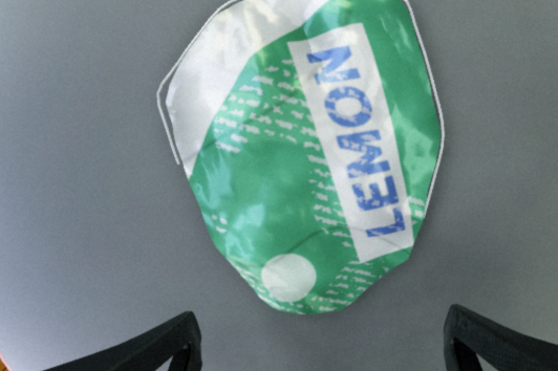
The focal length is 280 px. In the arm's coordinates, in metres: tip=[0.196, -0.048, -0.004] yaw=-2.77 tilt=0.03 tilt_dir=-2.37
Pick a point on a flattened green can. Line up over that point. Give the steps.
Flattened green can: at (290, 129)
Spot straight below the gripper: (317, 283)
Gap right in the image ~ -0.008 m
Gap up in the image ~ 0.068 m
Image right, in the arm's axes = (cos(yaw), sin(yaw)) = (cos(-2.77), sin(-2.77)) = (-0.932, -0.363)
Image up, in the arm's axes = (-sin(yaw), cos(yaw)) = (0.363, -0.932)
Move = gap right * image right + gap up * image up = -0.008 * (-0.932, -0.363) + 0.068 * (0.363, -0.932) = (0.032, -0.060) m
Goal = tip + move = (0.196, -0.048) + (0.032, -0.060) = (0.228, -0.108) m
Length of the move = sqrt(0.032**2 + (-0.060)**2) = 0.068 m
Already lined up (within 0.02 m)? 0.068 >= 0.02, so no
